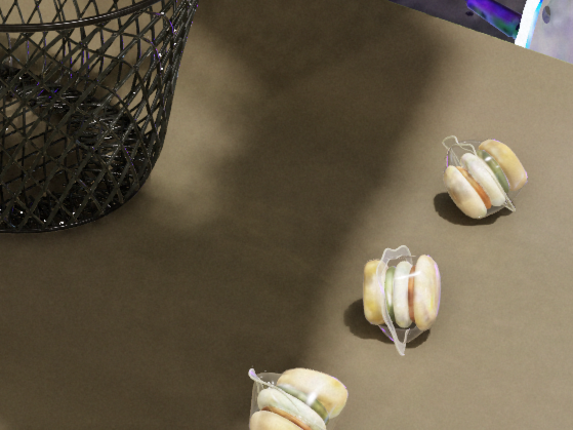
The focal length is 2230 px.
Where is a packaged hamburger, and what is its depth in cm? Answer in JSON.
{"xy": [397, 291], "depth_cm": 80.9}
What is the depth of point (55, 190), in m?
0.88
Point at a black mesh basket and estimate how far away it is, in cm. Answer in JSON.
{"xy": [178, 44], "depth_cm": 85.9}
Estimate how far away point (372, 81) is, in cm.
97.6
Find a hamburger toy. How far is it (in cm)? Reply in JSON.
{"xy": [495, 169], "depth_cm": 88.1}
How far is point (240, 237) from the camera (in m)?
0.87
